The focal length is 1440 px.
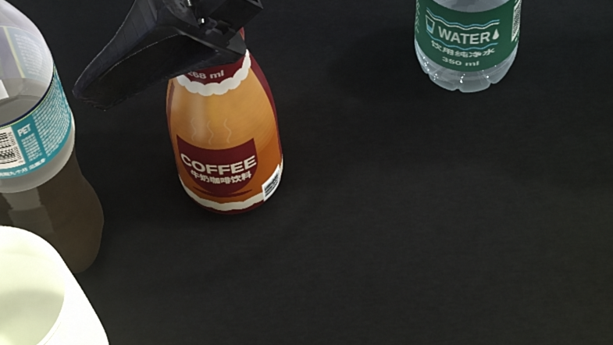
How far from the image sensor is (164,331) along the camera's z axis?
2.574ft

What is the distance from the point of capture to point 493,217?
0.812 metres

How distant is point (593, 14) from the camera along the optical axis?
2.910 ft

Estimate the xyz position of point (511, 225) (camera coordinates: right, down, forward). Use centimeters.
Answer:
(11.5, 3.0, 80.8)

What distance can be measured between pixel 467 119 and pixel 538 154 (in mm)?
47

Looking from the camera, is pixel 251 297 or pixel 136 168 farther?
pixel 136 168

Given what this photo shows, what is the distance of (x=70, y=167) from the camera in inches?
28.94

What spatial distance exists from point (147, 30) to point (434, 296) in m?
0.269

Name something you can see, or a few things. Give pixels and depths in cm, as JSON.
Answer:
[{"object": "brown coffee bottle", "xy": [234, 121], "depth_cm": 74.9}, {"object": "cola bottle", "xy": [18, 147], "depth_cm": 68.5}, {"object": "water bottle", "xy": [464, 23], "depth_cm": 79.8}]

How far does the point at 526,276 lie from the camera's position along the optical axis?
2.593 feet

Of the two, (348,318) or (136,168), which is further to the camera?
(136,168)

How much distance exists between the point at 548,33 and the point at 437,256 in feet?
0.564

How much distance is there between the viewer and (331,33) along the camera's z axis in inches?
35.06

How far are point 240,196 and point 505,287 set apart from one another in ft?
0.508

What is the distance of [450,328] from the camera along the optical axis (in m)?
0.776

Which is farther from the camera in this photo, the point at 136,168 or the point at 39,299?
the point at 136,168

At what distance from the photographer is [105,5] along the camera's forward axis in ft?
2.996

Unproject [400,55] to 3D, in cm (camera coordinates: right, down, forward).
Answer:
(5.8, -7.2, 87.8)
